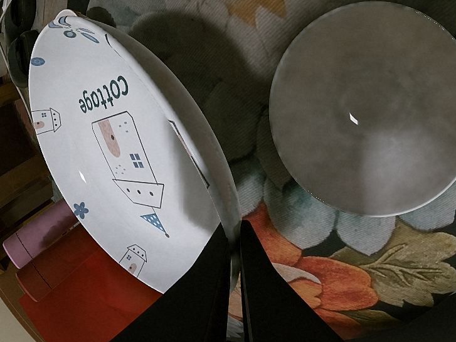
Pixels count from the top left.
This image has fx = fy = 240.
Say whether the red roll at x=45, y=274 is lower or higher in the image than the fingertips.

lower

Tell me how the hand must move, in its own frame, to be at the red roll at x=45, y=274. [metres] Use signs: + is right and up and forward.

[-0.313, -0.224, 0.063]

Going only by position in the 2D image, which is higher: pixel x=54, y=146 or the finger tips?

pixel x=54, y=146

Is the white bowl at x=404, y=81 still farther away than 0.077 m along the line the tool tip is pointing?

no

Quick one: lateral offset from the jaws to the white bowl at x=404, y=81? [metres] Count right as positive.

0.100

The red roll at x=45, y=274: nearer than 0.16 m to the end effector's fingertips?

no

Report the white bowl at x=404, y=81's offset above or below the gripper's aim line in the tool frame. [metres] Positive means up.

0.054

